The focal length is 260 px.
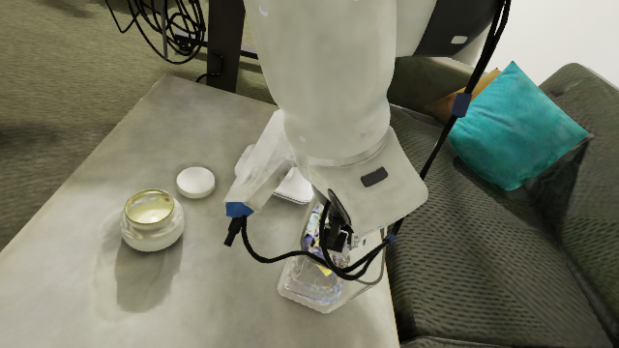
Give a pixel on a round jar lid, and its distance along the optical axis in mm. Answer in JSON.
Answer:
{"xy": [194, 184], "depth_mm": 460}

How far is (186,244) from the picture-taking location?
1.317 ft

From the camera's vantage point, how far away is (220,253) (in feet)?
1.34

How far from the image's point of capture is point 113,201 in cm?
41.0

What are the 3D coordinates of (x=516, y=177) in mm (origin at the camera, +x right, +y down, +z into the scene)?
(610, 10, 769)

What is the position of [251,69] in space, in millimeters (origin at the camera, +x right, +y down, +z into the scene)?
(-375, -684, 1704)

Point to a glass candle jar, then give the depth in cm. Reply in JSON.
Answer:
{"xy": [154, 220], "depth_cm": 36.3}

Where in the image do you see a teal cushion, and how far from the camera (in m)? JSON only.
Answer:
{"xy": [515, 133], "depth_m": 0.746}

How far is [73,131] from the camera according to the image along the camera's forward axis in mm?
985

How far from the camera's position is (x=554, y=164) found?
815mm

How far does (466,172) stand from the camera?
2.662 ft

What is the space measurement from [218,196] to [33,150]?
0.89 metres

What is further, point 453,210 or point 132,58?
point 132,58

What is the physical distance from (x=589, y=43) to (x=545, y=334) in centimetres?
116.1

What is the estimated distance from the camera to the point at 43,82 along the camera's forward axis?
109.7 centimetres

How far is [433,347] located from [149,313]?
479 mm

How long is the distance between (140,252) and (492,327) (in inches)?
26.79

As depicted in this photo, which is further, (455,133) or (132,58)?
(132,58)

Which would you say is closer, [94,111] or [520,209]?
[520,209]

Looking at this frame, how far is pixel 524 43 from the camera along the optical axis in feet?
4.37
